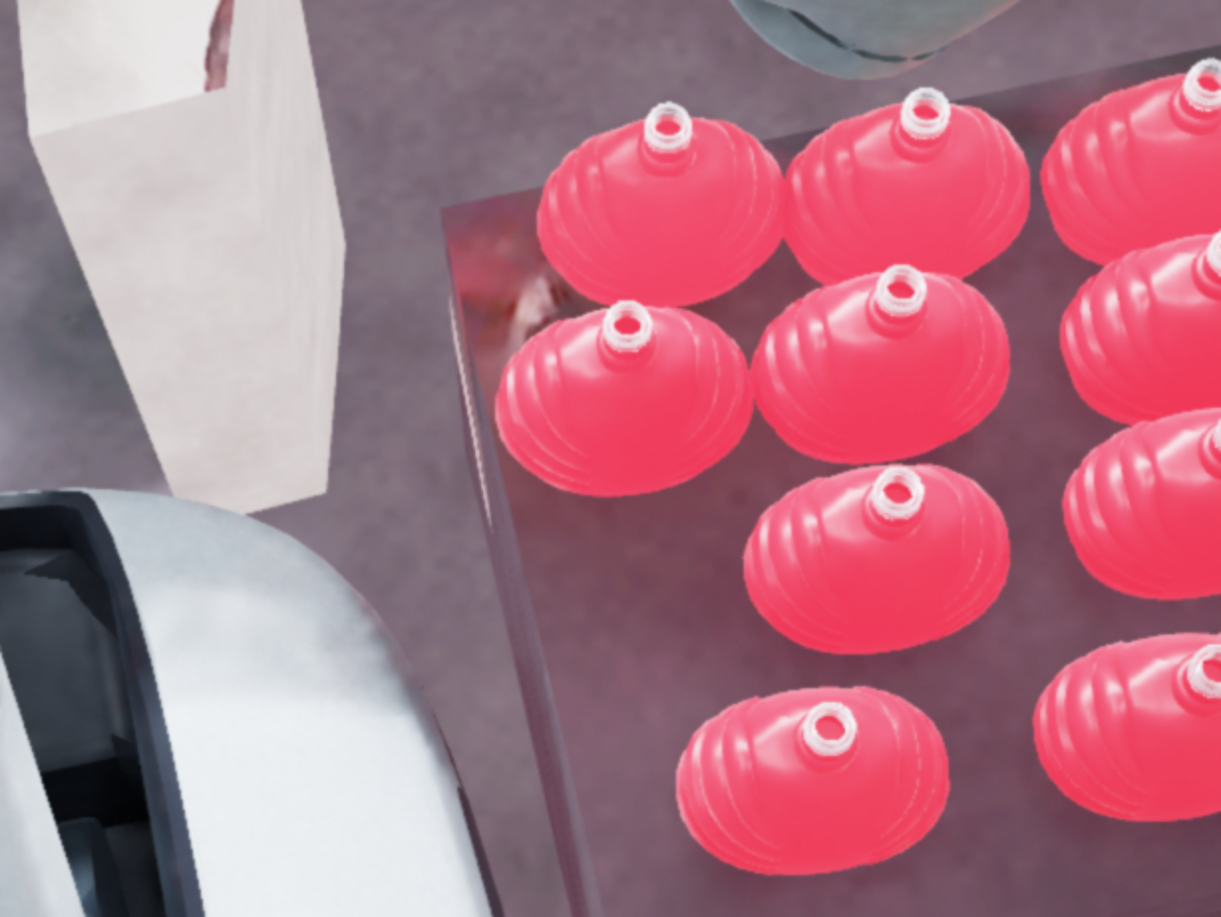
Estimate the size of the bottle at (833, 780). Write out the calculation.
Real span: about 13.5 cm
Edges: (676, 786), (948, 776)
Apparent span = sqrt((948 - 676)^2 + (786 - 776)^2) = 272 px
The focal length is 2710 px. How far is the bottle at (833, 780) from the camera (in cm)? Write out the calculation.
Depth = focal length * real span / apparent span = 2710 * 13.5 / 272 = 134.5 cm
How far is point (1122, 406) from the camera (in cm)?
144.2
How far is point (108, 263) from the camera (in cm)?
150.3
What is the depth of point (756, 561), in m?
1.395
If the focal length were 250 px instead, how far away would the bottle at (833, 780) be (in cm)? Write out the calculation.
Depth = focal length * real span / apparent span = 250 * 13.5 / 272 = 12.4 cm
